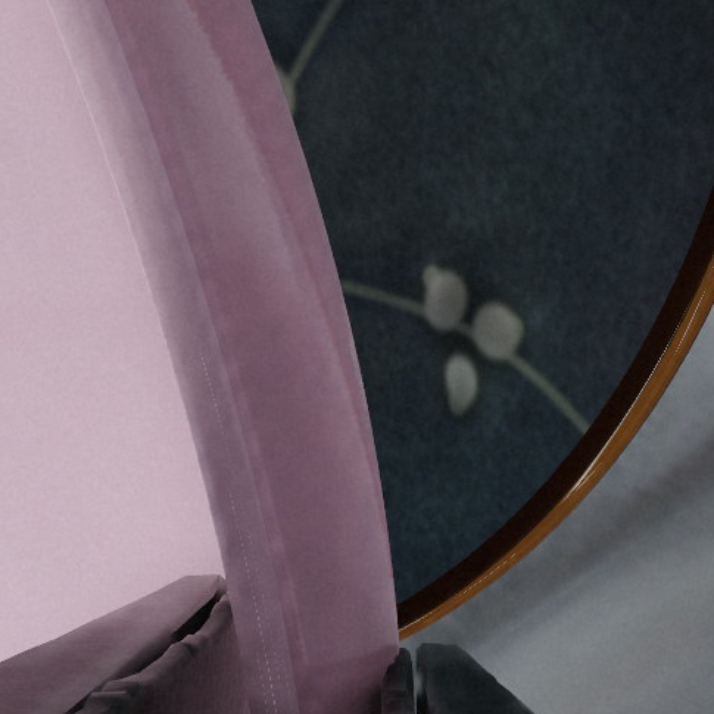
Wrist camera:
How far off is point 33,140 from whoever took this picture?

11.9 cm

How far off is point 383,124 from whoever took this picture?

17.2 cm

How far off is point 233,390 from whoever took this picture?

7.2 cm

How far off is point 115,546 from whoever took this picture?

12.7 cm

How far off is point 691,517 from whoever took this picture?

25.4 cm

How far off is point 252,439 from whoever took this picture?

7.3 cm

